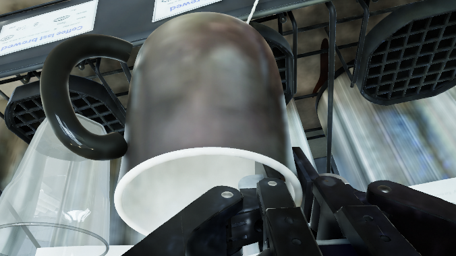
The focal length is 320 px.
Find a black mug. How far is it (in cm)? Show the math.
Position in the image: (233, 81)
Edges: (63, 144), (285, 102)
Size in pixels = √((285 − 63)² + (144 − 102)²) = 226 px
Physical size ≈ 9.6 cm
Distance from the camera = focal length × physical size / size in pixels = 320 × 9.6 / 226 = 13.6 cm
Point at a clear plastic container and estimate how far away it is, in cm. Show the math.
Position in the image: (41, 213)
Edges: (11, 181), (109, 234)
Size in pixels = √((109 − 11)² + (234 − 181)²) = 111 px
Physical size ≈ 8.5 cm
Distance from the camera = focal length × physical size / size in pixels = 320 × 8.5 / 111 = 24.5 cm
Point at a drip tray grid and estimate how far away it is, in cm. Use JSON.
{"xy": [451, 46], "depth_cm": 27.6}
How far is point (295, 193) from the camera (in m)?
0.135
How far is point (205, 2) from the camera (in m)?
0.261
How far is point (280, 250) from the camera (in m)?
0.083
